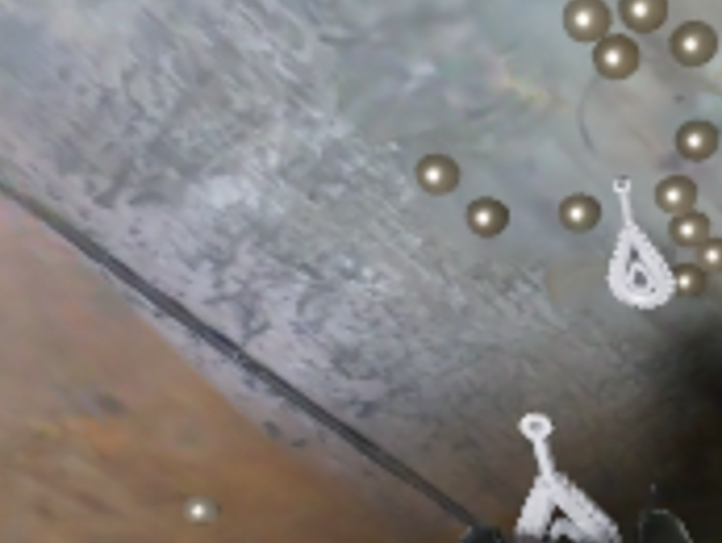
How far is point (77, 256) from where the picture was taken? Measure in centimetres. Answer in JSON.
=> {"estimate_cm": 16.8}
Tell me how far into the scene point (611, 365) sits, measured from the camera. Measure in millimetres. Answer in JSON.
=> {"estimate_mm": 165}
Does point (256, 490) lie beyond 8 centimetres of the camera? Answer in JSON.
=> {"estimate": true}
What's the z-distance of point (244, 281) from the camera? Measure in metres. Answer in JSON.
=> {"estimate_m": 0.166}
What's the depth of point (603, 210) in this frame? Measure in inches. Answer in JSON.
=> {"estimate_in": 5.7}
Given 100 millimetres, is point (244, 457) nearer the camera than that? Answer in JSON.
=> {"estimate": false}
